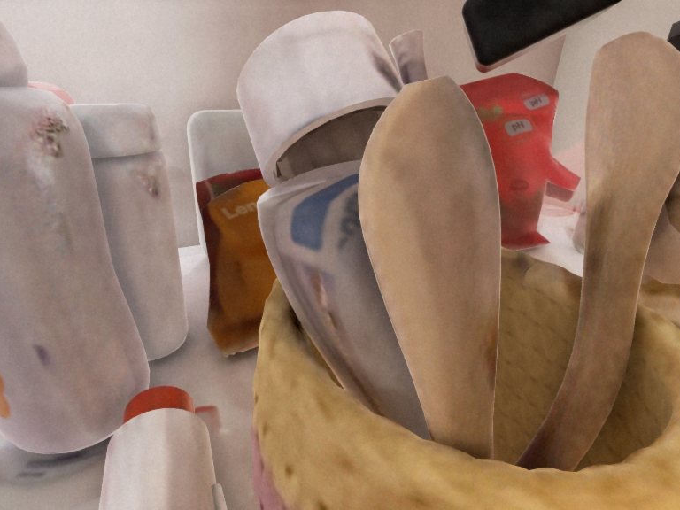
(1) Which object, the wooden utensil at (664, 130) or the spot at (471, 356), has more distance to the camera?
Solution: the wooden utensil at (664, 130)
(2) What depth would a depth sensor at the camera report for the long rounded utensil at (435, 150)?
Solution: 5.6 cm
(3) What's the depth of the white bottle at (43, 258) in this frame?
Solution: 11.4 cm
(4) How distant is the wooden utensil at (664, 130) from the spot at (590, 88)?
Solution: 3.6 cm
(5) Range to the spot at (19, 390)?
Solution: 12.4 cm
(6) Is the spot at (590, 88) less than 20 cm away from where the picture was taken? Yes or no?
Solution: yes
(7) How much more depth does the spot at (111, 194) have than the spot at (590, 245)?
Solution: 5.5 cm
